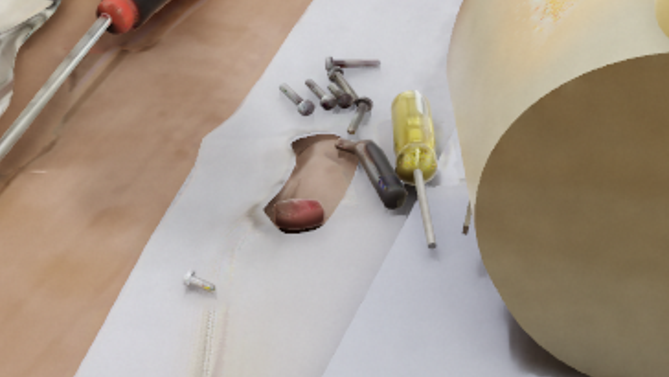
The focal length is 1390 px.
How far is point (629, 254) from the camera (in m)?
0.399
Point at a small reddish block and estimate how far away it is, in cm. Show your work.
Position in the image: (307, 217)
Endpoints: (273, 214), (324, 214)
Apparent span = 324 - 273 = 51 px
Actual span ≈ 1.9 cm
Depth = focal length · actual span / apparent span = 1390 · 1.9 / 51 = 51.8 cm
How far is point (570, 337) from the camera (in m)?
0.427
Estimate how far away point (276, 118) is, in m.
0.552
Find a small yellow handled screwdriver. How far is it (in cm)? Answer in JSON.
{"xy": [407, 138], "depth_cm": 51.5}
